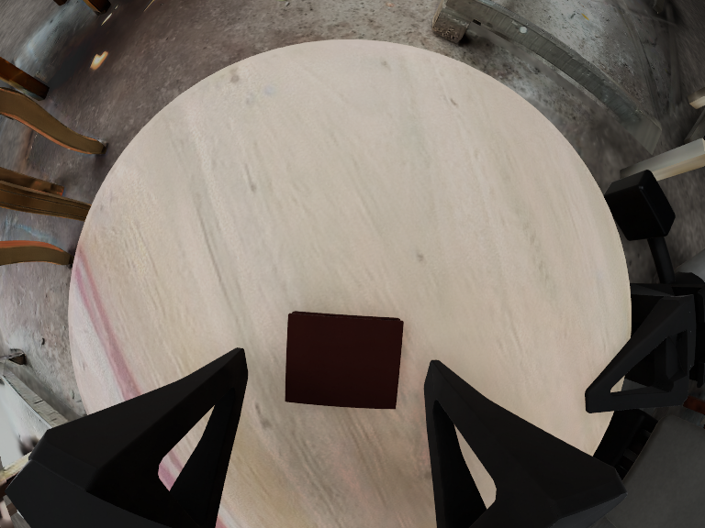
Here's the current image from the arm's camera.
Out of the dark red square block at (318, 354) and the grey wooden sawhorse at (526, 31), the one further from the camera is the grey wooden sawhorse.
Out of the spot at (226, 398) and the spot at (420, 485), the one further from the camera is the spot at (420, 485).
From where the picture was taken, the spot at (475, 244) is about 130 millimetres away.
